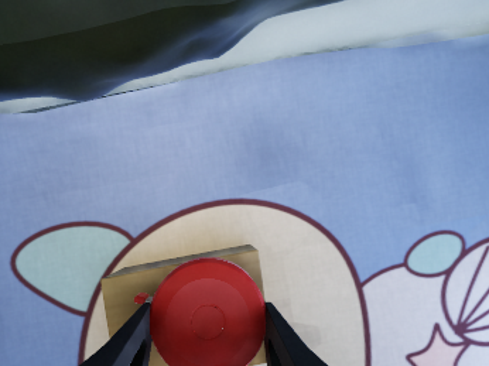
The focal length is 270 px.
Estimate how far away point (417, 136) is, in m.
0.180
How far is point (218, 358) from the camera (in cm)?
11.1
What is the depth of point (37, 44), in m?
0.083
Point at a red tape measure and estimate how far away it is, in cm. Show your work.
Pixel: (188, 331)
Endpoints: (154, 346), (261, 292)
Apparent size = √((261 - 154)² + (346 - 292)²) = 120 px
Actual size ≈ 5.1 cm
Distance from the camera = focal length × actual size / apparent size = 270 × 5.1 / 120 = 11.5 cm
